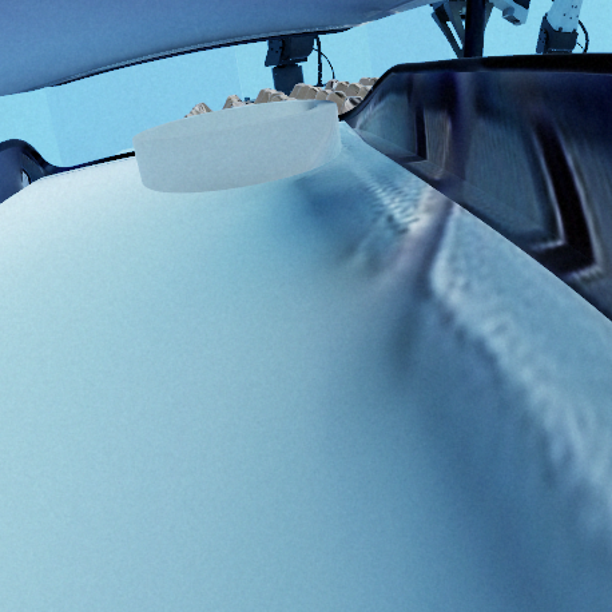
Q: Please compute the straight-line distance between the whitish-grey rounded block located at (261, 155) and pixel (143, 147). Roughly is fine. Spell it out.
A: five centimetres
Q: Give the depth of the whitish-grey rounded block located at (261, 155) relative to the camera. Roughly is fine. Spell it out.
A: twelve centimetres
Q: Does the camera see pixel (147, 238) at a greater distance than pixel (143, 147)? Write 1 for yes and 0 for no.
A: 0
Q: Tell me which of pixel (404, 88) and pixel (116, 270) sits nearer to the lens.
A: pixel (116, 270)
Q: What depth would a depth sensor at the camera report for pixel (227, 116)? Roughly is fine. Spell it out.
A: eighteen centimetres
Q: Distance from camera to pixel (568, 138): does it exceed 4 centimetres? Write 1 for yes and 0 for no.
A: 1
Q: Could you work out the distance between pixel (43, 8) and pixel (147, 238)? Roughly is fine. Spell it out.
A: six centimetres
